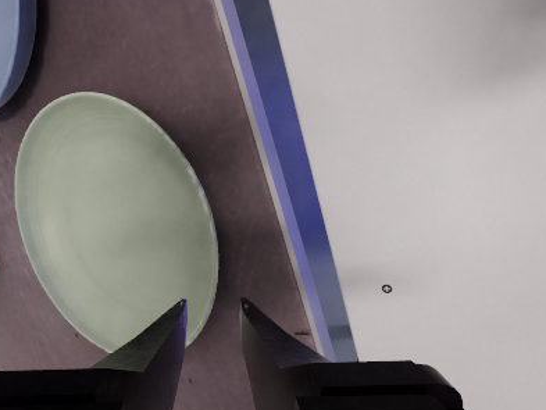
Operator: Kindly provide the distance between the green plate seen at x=142, y=207 and the spot at x=184, y=70.
Robot: The straight-line distance between the green plate seen at x=142, y=207 and the spot at x=184, y=70 is 9.8 cm.
Operator: Estimate the true distance between the spot at x=20, y=302 and the spot at x=85, y=123.
Robot: The distance of the spot at x=20, y=302 from the spot at x=85, y=123 is about 26.0 cm.
Operator: distance from camera to the green plate seen at x=142, y=207?
Robot: The distance between the lens and the green plate seen at x=142, y=207 is 20.4 cm.
Operator: How far into the scene is the spot at x=350, y=124, counting from the camera?
Robot: Measured from the camera, the spot at x=350, y=124 is 15.8 cm away.
